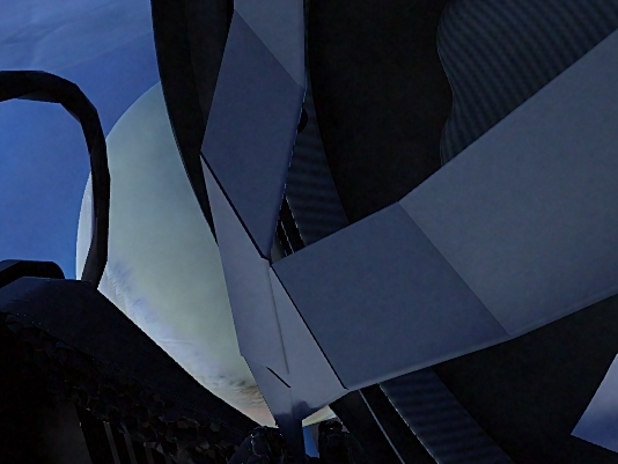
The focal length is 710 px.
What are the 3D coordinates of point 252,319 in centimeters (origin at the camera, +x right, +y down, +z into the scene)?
(-0.8, 1.2, 9.5)

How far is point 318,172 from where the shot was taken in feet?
0.780

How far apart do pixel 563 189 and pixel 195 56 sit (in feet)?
0.615

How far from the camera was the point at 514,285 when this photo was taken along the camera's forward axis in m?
0.062

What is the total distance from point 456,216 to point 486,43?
6.27 inches

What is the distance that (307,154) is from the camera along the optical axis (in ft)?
0.770

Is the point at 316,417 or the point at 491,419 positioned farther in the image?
the point at 316,417

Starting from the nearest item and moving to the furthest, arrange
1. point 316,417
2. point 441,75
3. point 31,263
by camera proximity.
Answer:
1. point 31,263
2. point 441,75
3. point 316,417

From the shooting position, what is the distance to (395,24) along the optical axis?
0.222 m

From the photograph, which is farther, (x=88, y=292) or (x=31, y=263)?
(x=31, y=263)

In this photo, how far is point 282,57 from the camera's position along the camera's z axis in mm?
95

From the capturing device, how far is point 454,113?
232 millimetres

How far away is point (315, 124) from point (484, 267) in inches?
6.76

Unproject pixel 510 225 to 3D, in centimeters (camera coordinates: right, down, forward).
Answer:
(1.8, -0.1, 6.3)

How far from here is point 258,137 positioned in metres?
0.094

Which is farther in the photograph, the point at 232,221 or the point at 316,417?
the point at 316,417

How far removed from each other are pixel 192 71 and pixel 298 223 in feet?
0.196

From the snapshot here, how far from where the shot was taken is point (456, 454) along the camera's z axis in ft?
0.679

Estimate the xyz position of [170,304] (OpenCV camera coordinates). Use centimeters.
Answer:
(-7.2, 3.8, 37.1)

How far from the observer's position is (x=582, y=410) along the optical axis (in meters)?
0.209

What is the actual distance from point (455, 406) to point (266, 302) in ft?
0.477

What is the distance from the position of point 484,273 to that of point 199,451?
0.273ft

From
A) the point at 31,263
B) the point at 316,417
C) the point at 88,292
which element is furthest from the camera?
the point at 316,417
